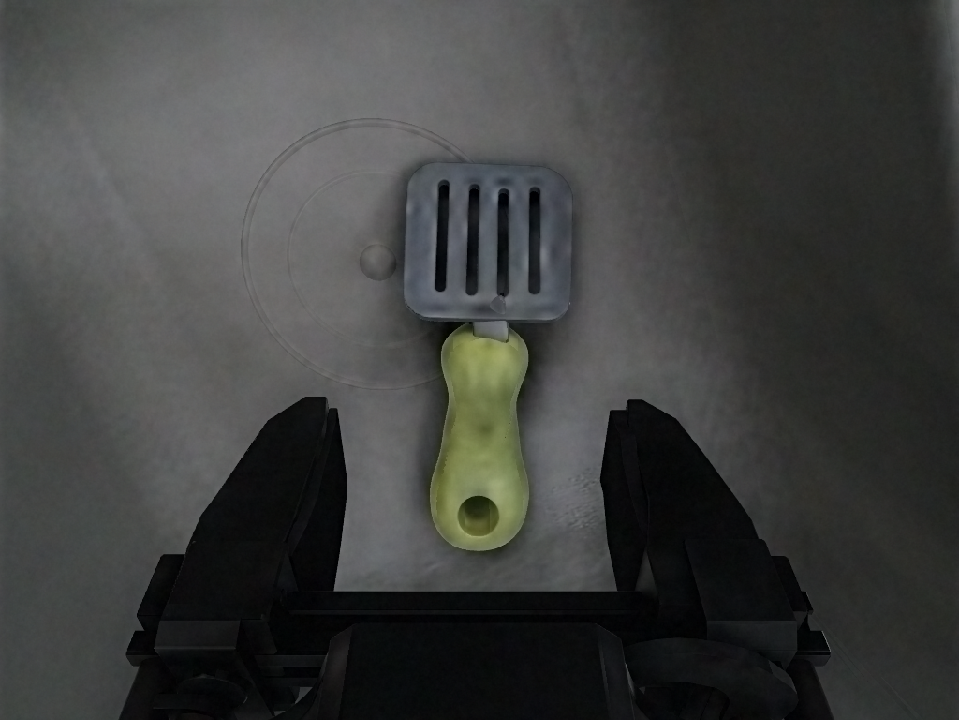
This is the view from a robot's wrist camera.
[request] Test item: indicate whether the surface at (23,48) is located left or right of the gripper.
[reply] left
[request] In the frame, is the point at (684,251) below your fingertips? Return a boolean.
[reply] false
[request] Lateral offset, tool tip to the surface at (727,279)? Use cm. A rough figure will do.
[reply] right 5 centimeters
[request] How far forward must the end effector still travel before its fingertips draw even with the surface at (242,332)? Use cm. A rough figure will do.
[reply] 3 centimeters
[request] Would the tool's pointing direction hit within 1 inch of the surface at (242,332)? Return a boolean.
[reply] false
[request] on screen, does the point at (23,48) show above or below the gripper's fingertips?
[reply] above
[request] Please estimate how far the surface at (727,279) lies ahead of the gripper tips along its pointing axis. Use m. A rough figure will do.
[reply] 0.02 meters
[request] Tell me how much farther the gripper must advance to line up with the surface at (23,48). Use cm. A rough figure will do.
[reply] 5 centimeters
